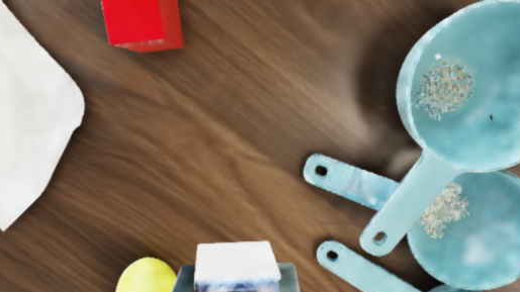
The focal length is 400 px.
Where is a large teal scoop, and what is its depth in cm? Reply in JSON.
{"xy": [458, 76], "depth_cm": 26.0}
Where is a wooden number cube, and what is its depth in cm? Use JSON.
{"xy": [231, 279], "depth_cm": 12.2}
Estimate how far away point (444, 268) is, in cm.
27.7
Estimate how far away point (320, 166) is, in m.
0.283
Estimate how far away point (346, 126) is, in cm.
27.6
